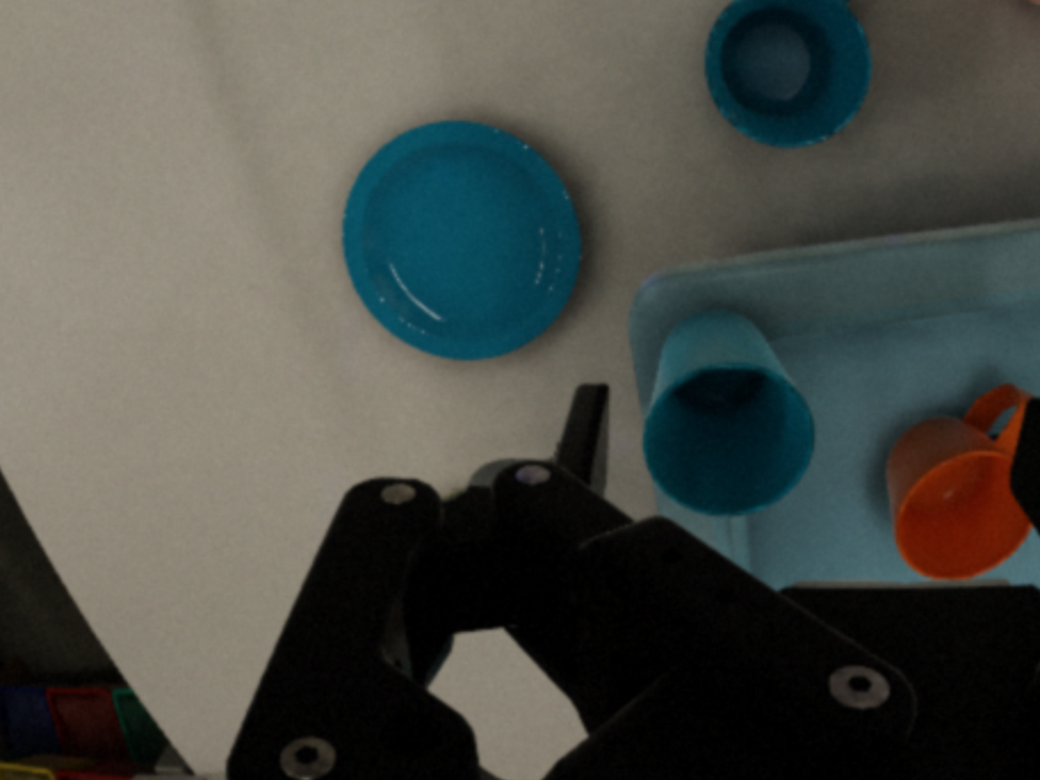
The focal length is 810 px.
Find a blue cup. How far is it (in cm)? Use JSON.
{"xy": [715, 457], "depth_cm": 22.0}
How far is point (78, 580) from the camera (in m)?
0.40
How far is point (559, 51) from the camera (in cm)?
29.7
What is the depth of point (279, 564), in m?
0.39
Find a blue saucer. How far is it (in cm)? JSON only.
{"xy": [439, 261], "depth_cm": 32.2}
